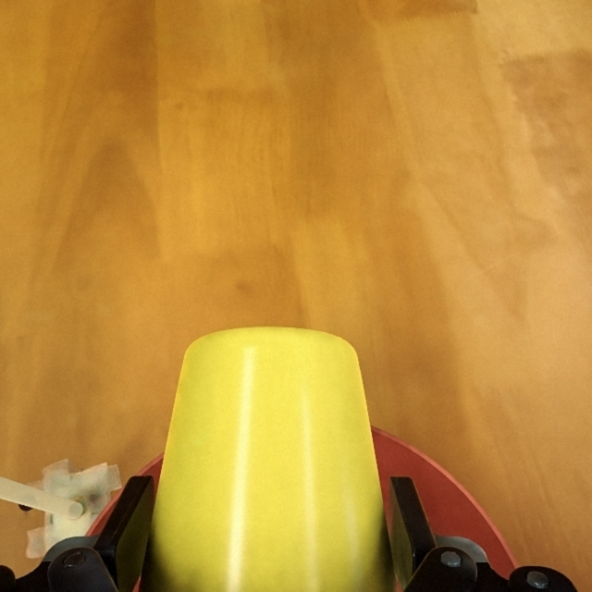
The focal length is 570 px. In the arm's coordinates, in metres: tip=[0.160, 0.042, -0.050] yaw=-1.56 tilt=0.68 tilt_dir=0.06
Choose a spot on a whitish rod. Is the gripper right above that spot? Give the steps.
Whitish rod: at (6, 488)
Where the gripper would land: (273, 487)
Error right in the picture ≈ -0.105 m
Error up in the picture ≈ 0.003 m
Picture right, in the arm's axes = (cos(yaw), sin(yaw)) = (cos(-1.56), sin(-1.56)) = (0.011, -1.000)
Picture up, in the arm's axes = (-sin(yaw), cos(yaw)) = (1.000, 0.011)
Move = error right × picture right + error up × picture up = -0.105 × (0.011, -1.000) + 0.003 × (1.000, 0.011) = (0.002, 0.105) m
Target = tip + move = (0.160, 0.042) + (0.002, 0.105) = (0.162, 0.147) m
Length of the move = √(0.002² + 0.105²) = 0.105 m
Lined up (within 0.02 m)? 0.105 ≥ 0.02, so no
